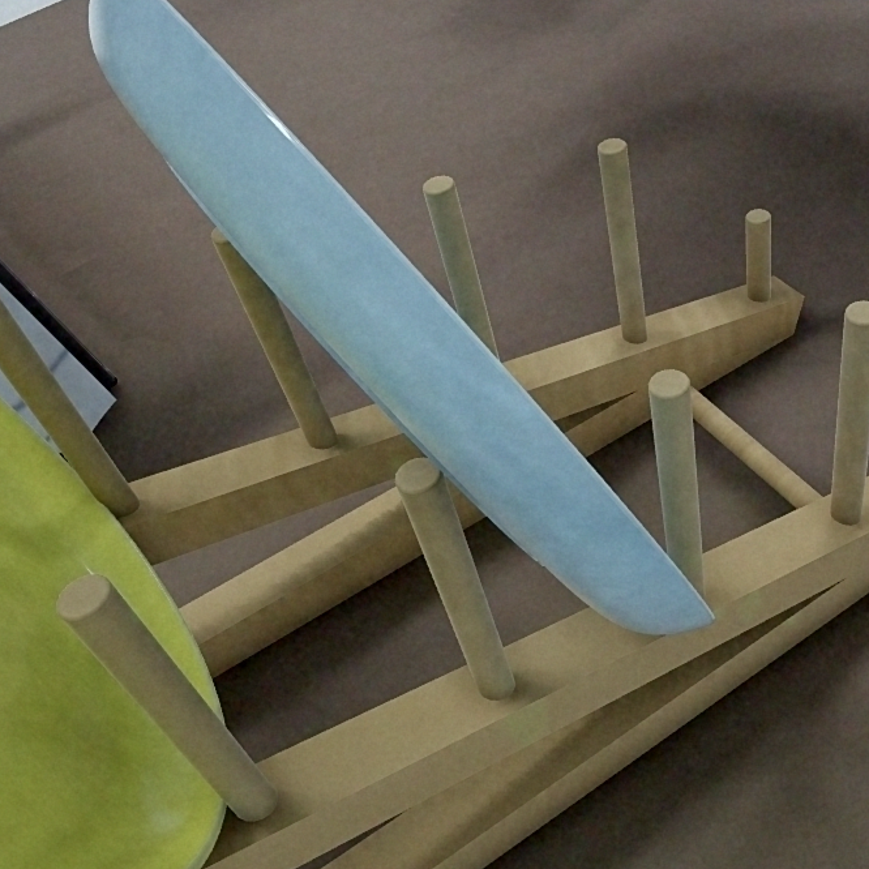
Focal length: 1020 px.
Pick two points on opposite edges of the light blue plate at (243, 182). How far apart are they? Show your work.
Real size ~ 14.5 cm
Edge pixels: (90, 0), (666, 634)
Size in the image = sqrt((666 - 90)**2 + (634 - 0)**2) = 857 px
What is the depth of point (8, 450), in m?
0.265
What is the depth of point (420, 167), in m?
0.518
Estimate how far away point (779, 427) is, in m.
0.363
